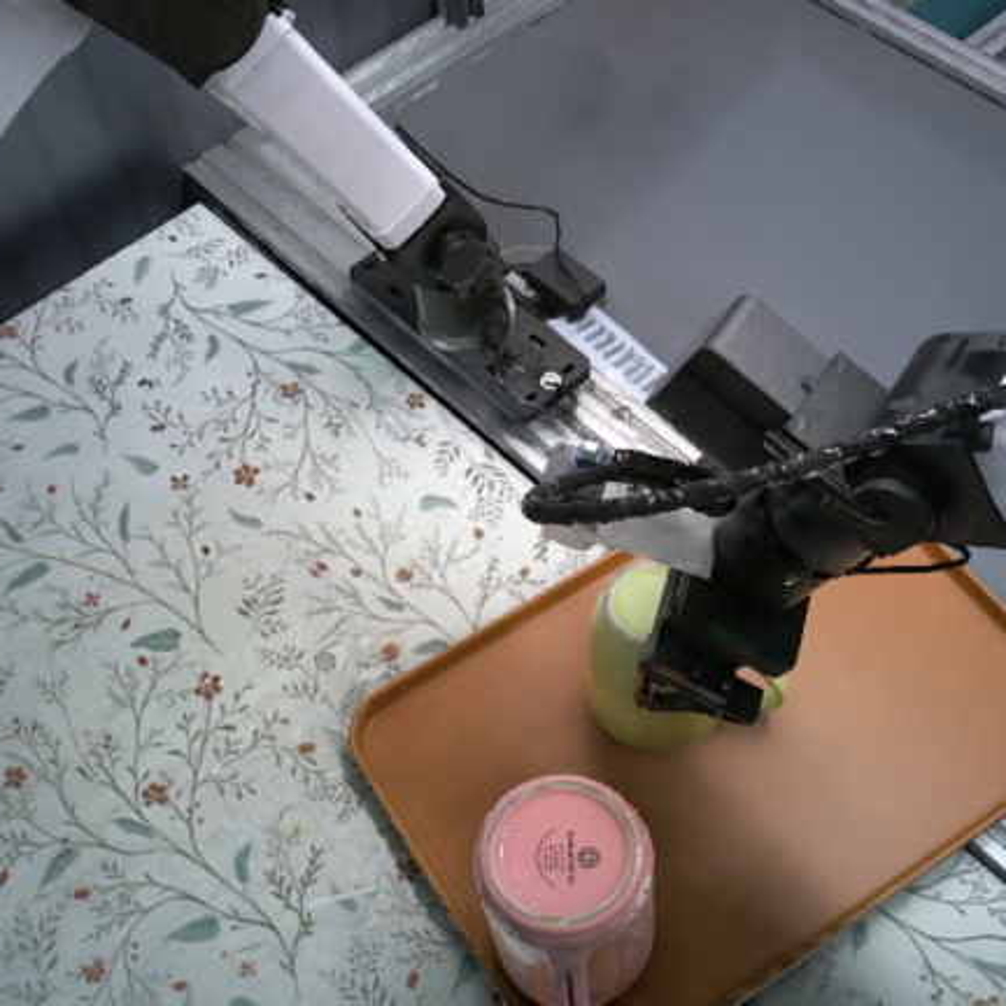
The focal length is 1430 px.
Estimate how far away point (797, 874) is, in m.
0.80
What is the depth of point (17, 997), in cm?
79.8
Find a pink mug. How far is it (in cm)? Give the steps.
Position in the image: (583, 834)
Edge pixels: (477, 890), (651, 890)
Size in pixels = 651 - 477 = 174 px
Real size ≈ 8.4 cm
Distance = focal length × real size / size in pixels = 1430 × 8.4 / 174 = 69.0 cm
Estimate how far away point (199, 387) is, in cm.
104.5
